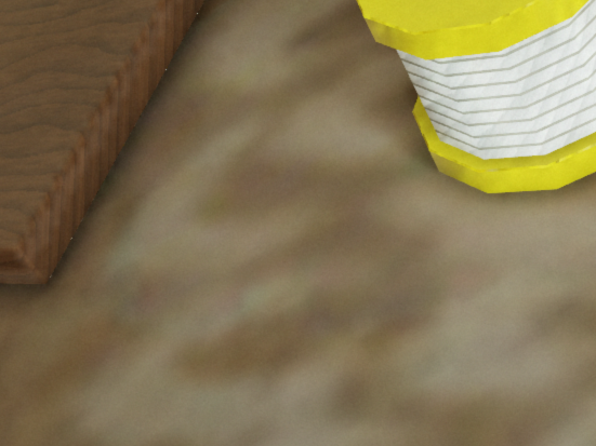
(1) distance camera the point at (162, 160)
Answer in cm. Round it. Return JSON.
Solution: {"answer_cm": 29}
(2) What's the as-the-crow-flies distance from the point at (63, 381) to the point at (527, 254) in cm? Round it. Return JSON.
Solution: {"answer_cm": 9}
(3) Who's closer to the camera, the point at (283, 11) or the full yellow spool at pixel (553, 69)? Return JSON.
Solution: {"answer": "full yellow spool at pixel (553, 69)"}
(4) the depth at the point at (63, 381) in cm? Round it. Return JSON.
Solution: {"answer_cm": 26}
